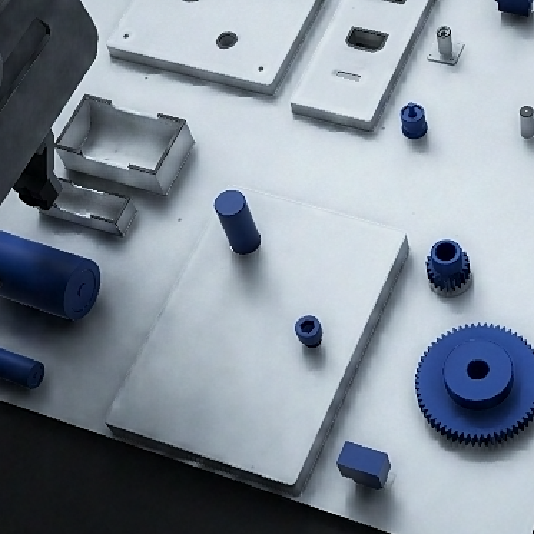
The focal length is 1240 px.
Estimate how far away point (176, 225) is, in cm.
68.6
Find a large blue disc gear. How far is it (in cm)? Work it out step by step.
Pixel: (471, 401)
Opposite edges: (479, 323), (479, 446)
Size in the image = 446 − 323 = 123 px
Actual size ≈ 6.4 cm
Depth = focal length × actual size ÷ size in the image = 1240 × 6.4 ÷ 123 = 64.5 cm
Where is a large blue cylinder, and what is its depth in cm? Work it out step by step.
Pixel: (68, 282)
Opposite edges: (26, 304), (46, 245)
Size in the image = √((46 − 26)² + (304 − 245)²) = 62 px
Actual size ≈ 3.3 cm
Depth = focal length × actual size ÷ size in the image = 1240 × 3.3 ÷ 62 = 66.0 cm
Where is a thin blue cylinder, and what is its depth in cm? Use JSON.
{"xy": [19, 372], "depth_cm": 63.7}
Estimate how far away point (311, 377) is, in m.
0.617
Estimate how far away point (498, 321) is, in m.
0.635
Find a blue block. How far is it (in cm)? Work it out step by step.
Pixel: (354, 460)
Opposite edges: (337, 457), (387, 473)
Size in the image = √((387 − 337)² + (473 − 457)²) = 52 px
Actual size ≈ 2.5 cm
Depth = focal length × actual size ÷ size in the image = 1240 × 2.5 ÷ 52 = 59.6 cm
